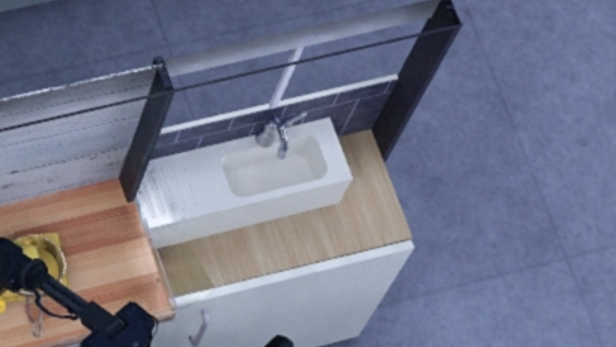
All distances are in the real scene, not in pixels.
Prompt: Next, the distance between the point at <577, 296> and the point at <541, 162>.
Response: I get 0.28 m.

Prompt: Find the depth of the point at <475, 281>.
Response: Roughly 4.94 m from the viewpoint.

Prompt: Checking: how far is the point at <499, 202> from the point at <484, 307>?
Response: About 0.22 m apart.

Prompt: In this picture, how far from the camera is the point at <499, 202>?
Response: 5.01 m or so.

Prompt: How far is the point at <541, 162> from me, looking through this camera?
Response: It's roughly 5.07 m from the lens.

Prompt: camera to the point at <439, 272> distance pls
Response: It's 4.93 m away.

Prompt: Depth reading at the point at <577, 296>?
Response: It's 4.97 m away.

